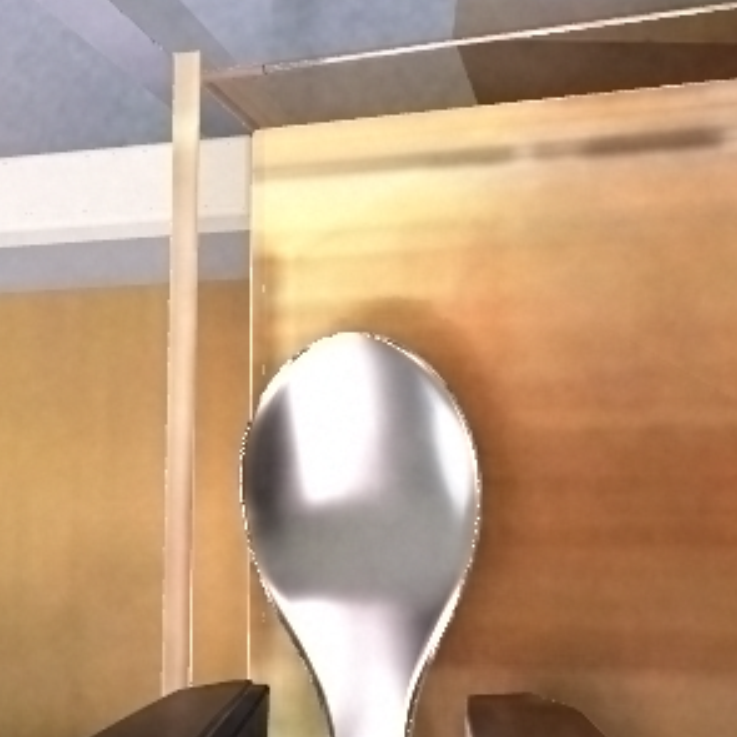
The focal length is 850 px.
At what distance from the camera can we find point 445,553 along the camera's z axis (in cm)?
10.6

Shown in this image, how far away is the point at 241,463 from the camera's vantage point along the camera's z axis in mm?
112

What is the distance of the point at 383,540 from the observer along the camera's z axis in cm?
11.0

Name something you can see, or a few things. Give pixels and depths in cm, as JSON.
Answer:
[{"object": "spoon", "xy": [375, 595], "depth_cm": 10.9}]

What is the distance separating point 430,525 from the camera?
108 mm

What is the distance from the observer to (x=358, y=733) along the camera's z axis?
4.31 inches

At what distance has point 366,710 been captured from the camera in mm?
109

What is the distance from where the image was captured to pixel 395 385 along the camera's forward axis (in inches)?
4.25

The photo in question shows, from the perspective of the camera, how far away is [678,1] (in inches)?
5.00

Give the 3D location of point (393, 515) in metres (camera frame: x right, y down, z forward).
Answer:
(0.004, 0.018, 0.110)
